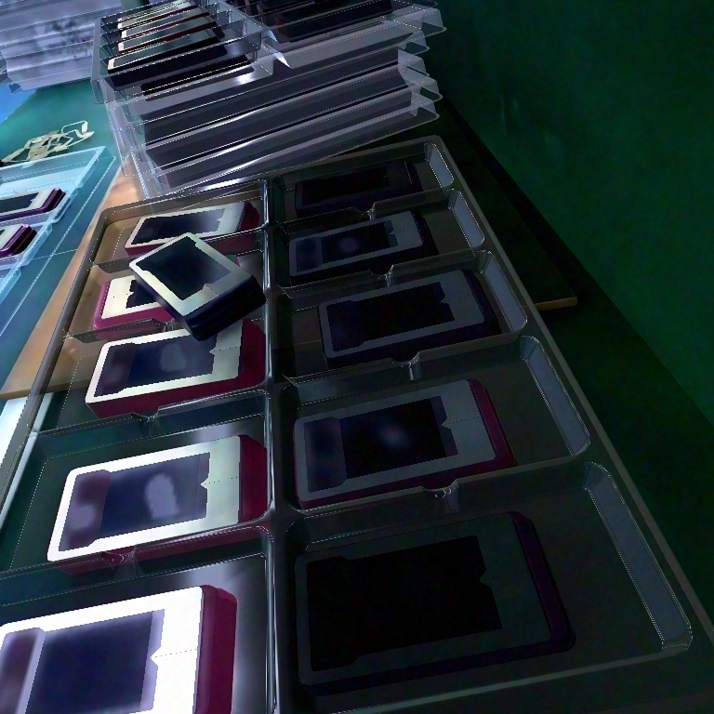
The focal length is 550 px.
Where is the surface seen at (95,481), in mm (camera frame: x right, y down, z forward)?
(-137, 65, 290)

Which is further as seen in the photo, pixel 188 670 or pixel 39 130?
pixel 39 130

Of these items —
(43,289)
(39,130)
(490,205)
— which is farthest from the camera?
(39,130)

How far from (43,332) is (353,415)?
28.2cm

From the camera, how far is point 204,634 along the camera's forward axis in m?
0.226

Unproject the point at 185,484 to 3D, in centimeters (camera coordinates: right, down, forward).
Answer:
(-8.7, 6.4, 27.9)

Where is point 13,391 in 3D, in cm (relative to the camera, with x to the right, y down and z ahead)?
(-23.6, 2.4, 37.9)

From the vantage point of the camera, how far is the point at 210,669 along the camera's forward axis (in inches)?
8.52

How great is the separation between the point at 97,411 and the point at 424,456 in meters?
0.202

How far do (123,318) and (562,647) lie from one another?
0.325 meters

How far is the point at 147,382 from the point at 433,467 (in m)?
0.182

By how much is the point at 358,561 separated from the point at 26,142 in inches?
35.47

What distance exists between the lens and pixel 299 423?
0.961 feet

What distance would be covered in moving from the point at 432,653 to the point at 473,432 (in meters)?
0.100

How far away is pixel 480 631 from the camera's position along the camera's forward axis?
206 millimetres

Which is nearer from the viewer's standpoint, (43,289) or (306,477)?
(306,477)

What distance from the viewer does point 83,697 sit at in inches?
8.59

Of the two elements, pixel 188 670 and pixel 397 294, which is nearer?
pixel 188 670

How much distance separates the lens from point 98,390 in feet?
1.100

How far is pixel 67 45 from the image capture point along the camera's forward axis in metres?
1.074

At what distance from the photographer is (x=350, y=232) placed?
41.1cm

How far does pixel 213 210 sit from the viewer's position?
1.554 ft

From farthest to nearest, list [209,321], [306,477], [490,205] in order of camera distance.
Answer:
[490,205]
[209,321]
[306,477]
